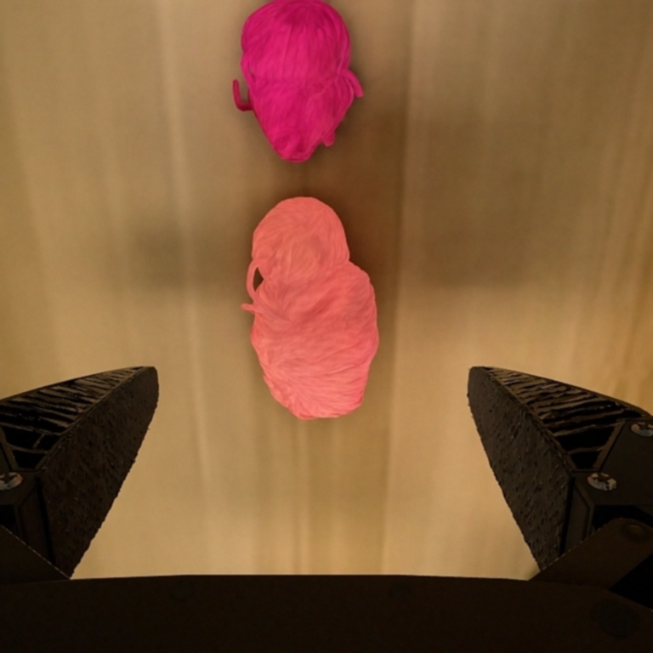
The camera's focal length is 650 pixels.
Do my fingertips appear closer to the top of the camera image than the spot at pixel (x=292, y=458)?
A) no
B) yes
B) yes
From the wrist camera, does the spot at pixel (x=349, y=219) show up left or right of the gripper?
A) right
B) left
A) right
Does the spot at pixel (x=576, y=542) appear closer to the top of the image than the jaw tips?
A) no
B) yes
A) no
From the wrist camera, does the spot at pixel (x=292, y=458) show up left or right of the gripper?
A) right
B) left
B) left
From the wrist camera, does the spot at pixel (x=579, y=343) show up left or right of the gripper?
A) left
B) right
B) right
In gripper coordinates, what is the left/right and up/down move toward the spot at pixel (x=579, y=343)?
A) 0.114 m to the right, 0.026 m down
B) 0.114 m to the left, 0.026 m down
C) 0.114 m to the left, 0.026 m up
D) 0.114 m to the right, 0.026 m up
A) 0.114 m to the right, 0.026 m down
